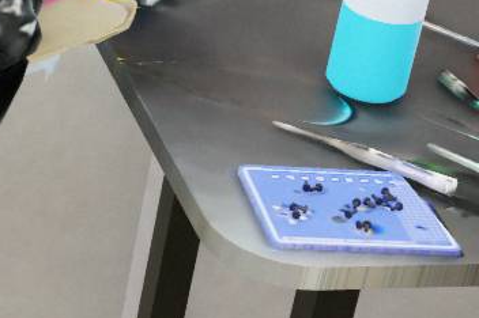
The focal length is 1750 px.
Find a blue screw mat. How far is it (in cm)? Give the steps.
Pixel: (272, 188)
Edges: (252, 206), (433, 214)
Apparent size = √((433 − 252)² + (214 − 206)²) = 181 px
Physical size ≈ 14.4 cm
Distance from the camera = focal length × physical size / apparent size = 1750 × 14.4 / 181 = 139.2 cm
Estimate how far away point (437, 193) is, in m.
1.383
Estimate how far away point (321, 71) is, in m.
1.551
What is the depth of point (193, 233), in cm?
190.2
